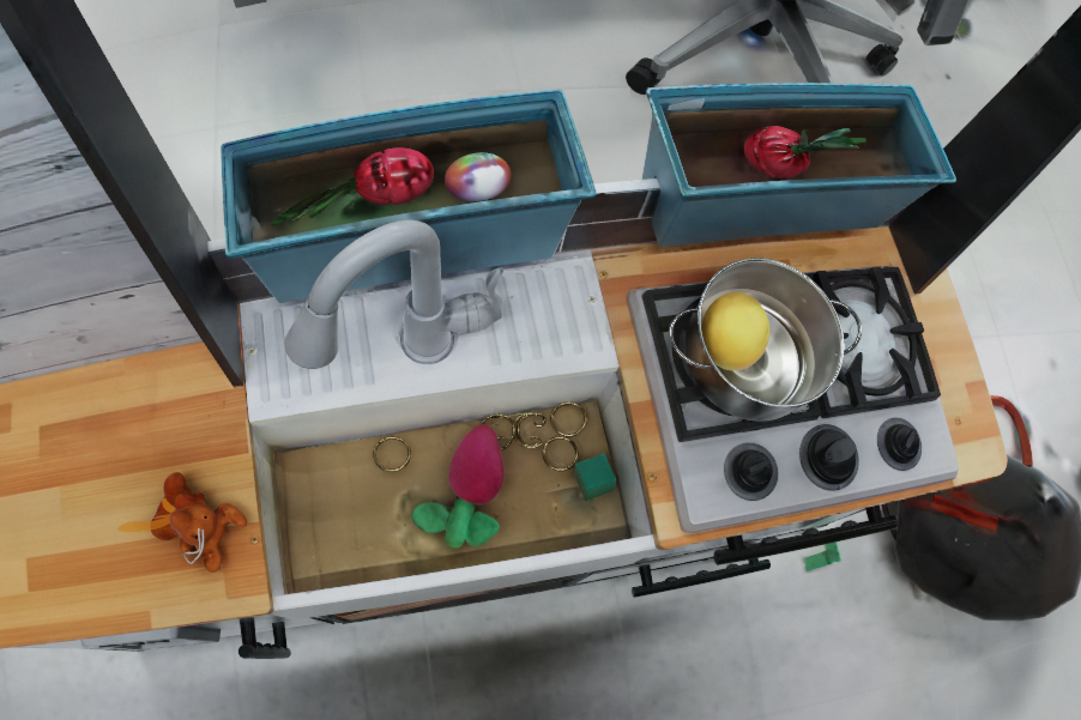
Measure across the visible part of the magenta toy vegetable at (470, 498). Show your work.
Real size ~ 9.0 cm
Edge pixels: (444, 537), (500, 455)
Size in pixels = sqrt((500 - 444)**2 + (537 - 455)**2) = 99 px
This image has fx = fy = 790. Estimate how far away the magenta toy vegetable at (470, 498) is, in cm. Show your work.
Distance = focal length * real size / size in pixels = 790 * 9.0 / 99 = 71.8 cm
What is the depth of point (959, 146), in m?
0.566
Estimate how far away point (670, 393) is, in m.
0.647
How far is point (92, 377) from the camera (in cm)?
68.0
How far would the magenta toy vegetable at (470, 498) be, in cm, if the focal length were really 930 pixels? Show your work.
Distance = focal length * real size / size in pixels = 930 * 9.0 / 99 = 84.5 cm
